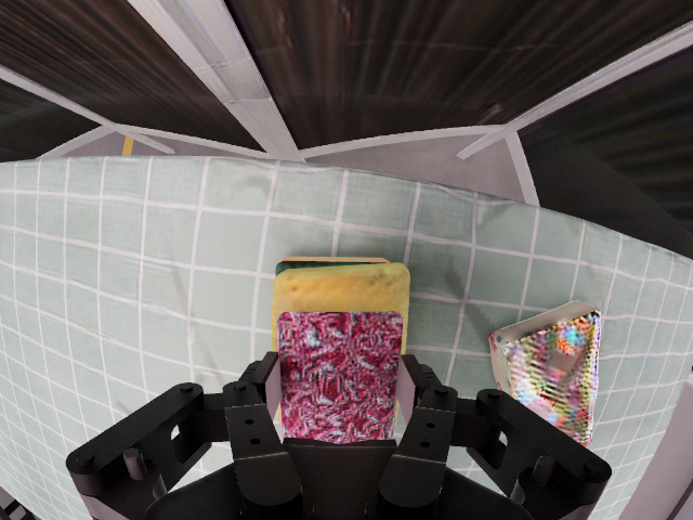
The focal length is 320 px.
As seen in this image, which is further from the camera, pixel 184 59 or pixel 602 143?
pixel 602 143

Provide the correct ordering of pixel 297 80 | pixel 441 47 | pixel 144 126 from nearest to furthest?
pixel 441 47
pixel 297 80
pixel 144 126

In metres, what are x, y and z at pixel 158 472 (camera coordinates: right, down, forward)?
(-0.049, 0.055, 0.061)

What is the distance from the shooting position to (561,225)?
0.670 ft

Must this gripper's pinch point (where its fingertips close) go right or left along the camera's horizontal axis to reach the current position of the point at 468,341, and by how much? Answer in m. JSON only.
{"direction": "right", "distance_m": 0.090}

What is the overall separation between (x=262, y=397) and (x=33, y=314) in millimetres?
297

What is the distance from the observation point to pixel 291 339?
0.456 feet

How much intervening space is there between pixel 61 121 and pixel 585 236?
3.165ft

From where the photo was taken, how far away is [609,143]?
36.8cm

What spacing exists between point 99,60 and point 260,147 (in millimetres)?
358

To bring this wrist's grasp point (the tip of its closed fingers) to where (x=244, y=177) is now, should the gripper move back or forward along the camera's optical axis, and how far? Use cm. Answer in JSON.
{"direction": "forward", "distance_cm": 5.3}

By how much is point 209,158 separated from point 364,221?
113 mm

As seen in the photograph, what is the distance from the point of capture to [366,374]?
0.14m

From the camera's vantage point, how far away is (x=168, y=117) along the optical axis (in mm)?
480

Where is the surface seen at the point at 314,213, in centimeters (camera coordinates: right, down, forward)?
(-2.0, -2.9, 20.1)

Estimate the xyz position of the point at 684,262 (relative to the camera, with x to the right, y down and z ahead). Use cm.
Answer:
(34.8, 0.3, 20.0)

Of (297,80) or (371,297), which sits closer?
(371,297)

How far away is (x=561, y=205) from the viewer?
0.56 meters

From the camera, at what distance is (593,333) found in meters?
0.18

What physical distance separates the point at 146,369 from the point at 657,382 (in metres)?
0.51

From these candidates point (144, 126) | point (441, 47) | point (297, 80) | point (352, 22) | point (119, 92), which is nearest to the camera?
point (352, 22)

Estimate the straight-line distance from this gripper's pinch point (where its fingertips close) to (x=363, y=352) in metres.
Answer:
0.02

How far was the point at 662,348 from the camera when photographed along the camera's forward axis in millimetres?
217

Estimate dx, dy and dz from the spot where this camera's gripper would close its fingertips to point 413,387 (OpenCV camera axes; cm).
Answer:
(2.8, -0.6, -3.1)

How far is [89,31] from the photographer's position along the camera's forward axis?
0.17 m

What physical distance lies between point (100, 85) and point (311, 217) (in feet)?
1.44

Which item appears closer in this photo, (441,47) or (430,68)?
(441,47)
